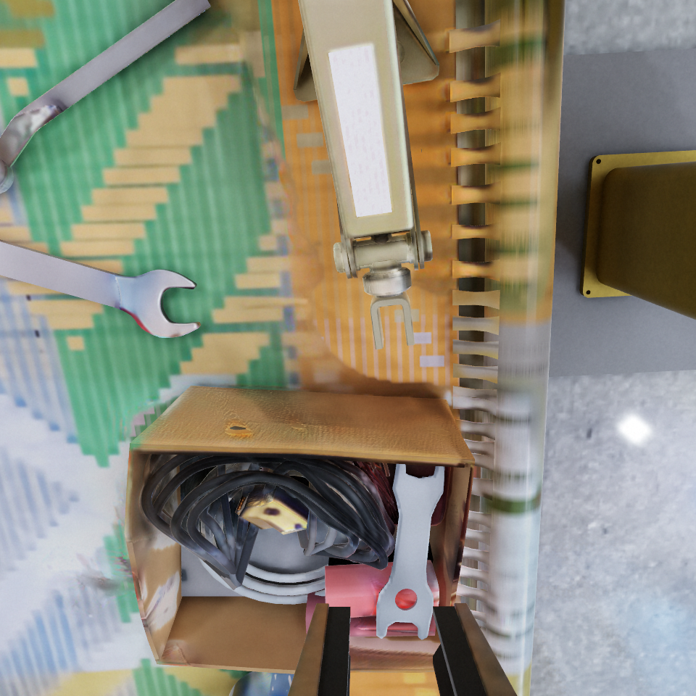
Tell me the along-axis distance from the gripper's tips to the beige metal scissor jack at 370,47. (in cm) Approximately 0.7cm
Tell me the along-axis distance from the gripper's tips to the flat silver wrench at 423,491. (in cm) Approximately 11.9cm
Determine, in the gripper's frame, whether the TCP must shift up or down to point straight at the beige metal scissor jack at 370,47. Up
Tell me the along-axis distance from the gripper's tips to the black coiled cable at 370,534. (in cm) Approximately 11.2cm
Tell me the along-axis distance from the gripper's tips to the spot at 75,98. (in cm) Approximately 10.9cm
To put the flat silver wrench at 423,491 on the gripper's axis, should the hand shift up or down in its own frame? Up
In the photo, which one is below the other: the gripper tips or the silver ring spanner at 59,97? The gripper tips
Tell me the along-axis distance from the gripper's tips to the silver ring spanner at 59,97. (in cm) Approximately 10.7cm
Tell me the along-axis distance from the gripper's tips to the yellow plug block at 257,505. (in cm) Approximately 10.4cm
